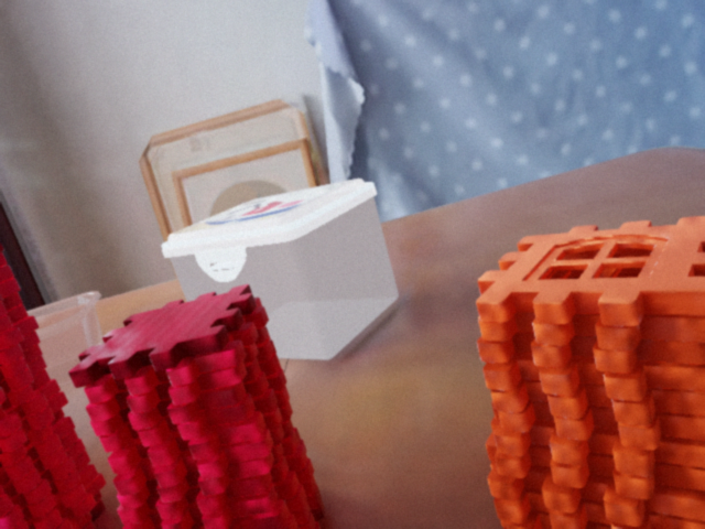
How much more distant than the orange tile seen at 513,289 is the spot at pixel 26,379?
(A) 15.2 centimetres (B) 8.8 centimetres
-> B
How much is the distance from the orange tile seen at 513,289 to the spot at pixel 658,459?
(A) 3.4 centimetres (B) 6.8 centimetres (C) 4.8 centimetres (D) 2.4 centimetres
-> C
depth of the red tile seen at 18,484
(A) 43.3 centimetres (B) 21.0 centimetres (C) 89.3 centimetres (D) 184.3 centimetres
-> B
Is the spot at pixel 184,524 more in the foreground than the spot at pixel 658,459?
(A) Yes (B) No
-> B
Which has the larger distance to the camera, the spot at pixel 484,345 or the spot at pixel 312,379?
(A) the spot at pixel 312,379 (B) the spot at pixel 484,345
-> A
Give the depth of the spot at pixel 327,364 relative to the camera.
(A) 158.3 centimetres (B) 72.3 centimetres (C) 33.1 centimetres
-> C
